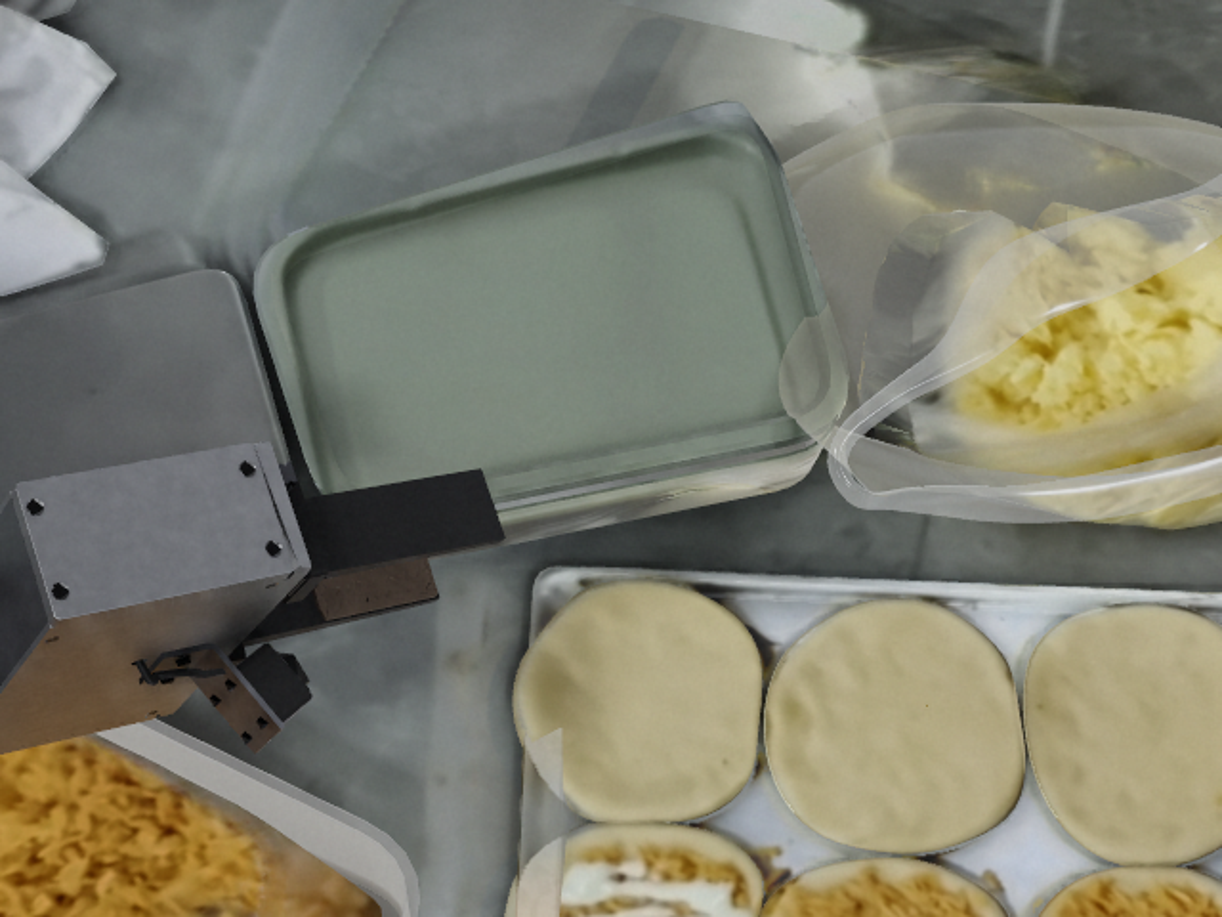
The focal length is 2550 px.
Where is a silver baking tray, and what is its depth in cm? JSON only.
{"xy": [779, 854], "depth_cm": 99.7}
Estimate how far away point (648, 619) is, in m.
1.024
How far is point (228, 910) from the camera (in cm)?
97.7
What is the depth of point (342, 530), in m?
0.832
